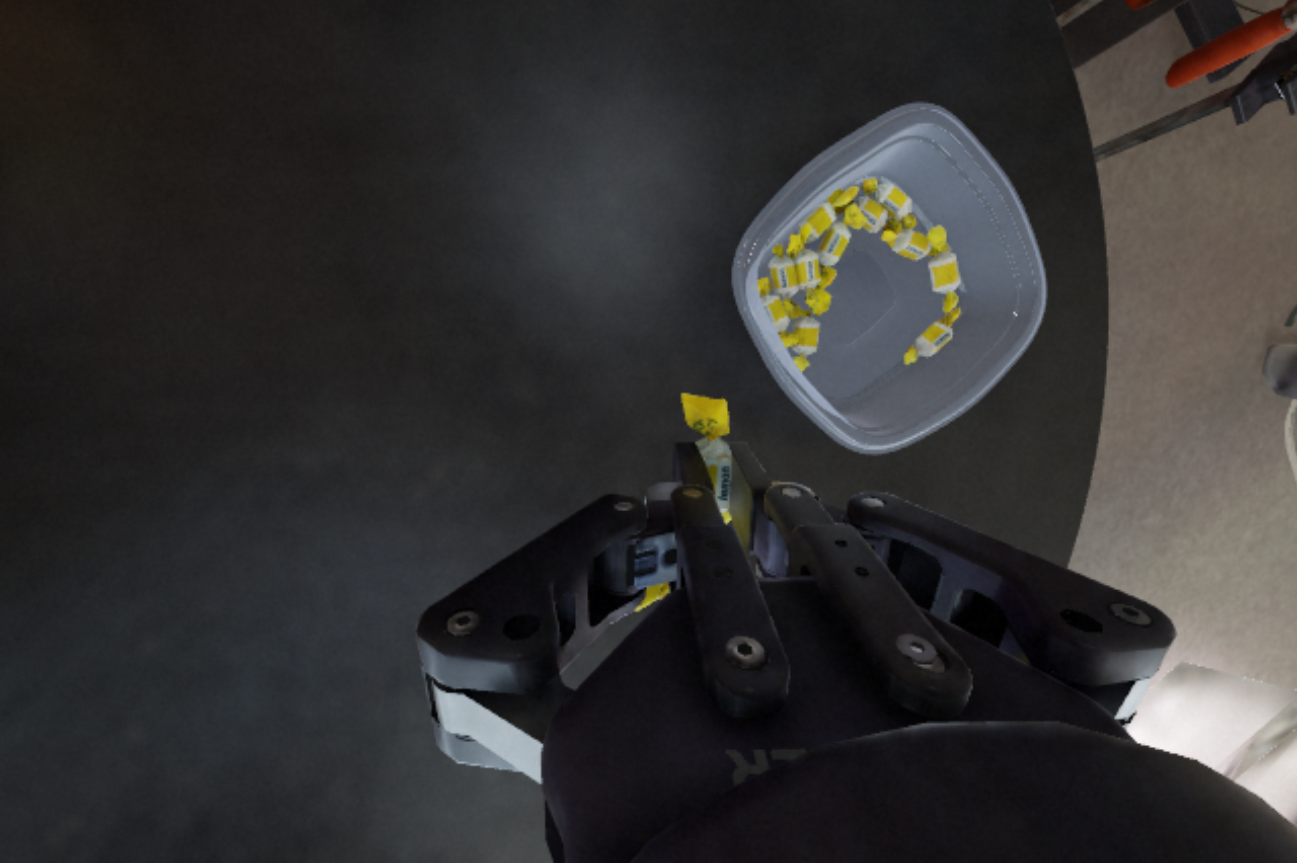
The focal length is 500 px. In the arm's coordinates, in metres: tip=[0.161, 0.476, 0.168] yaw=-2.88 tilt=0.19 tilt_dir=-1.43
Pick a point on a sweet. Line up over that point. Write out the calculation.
Sweet: pixel (815, 304)
Spot straight below the gripper: (658, 407)
Offset right in the image ≈ 0.101 m
Offset up in the image ≈ 0.070 m
Image right, in the arm's axes = (cos(yaw), sin(yaw)) = (cos(-2.88), sin(-2.88)) = (-0.966, -0.259)
Image up, in the arm's axes = (-sin(yaw), cos(yaw)) = (0.259, -0.966)
Move = offset right × image right + offset up × image up = 0.101 × (-0.966, -0.259) + 0.070 × (0.259, -0.966) = (-0.079, -0.094) m
New position = tip + move = (0.161, 0.476) + (-0.079, -0.094) = (0.082, 0.382) m
Distance to move = √((-0.079)² + (-0.094)²) = 0.123 m
Already lined up (within 0.02 m)? 0.123 ≥ 0.02, so no
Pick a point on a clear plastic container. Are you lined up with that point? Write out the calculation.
Clear plastic container: pixel (900, 308)
Spot straight below the gripper: (658, 407)
Offset right in the image ≈ 0.169 m
Offset up in the image ≈ 0.070 m
Image right, in the arm's axes = (cos(yaw), sin(yaw)) = (cos(-2.88), sin(-2.88)) = (-0.966, -0.259)
Image up, in the arm's axes = (-sin(yaw), cos(yaw)) = (0.259, -0.966)
Move = offset right × image right + offset up × image up = 0.169 × (-0.966, -0.259) + 0.070 × (0.259, -0.966) = (-0.145, -0.111) m
New position = tip + move = (0.161, 0.476) + (-0.145, -0.111) = (0.016, 0.365) m
Distance to move = √((-0.145)² + (-0.111)²) = 0.183 m
Lined up (within 0.02 m)? 0.183 ≥ 0.02, so no
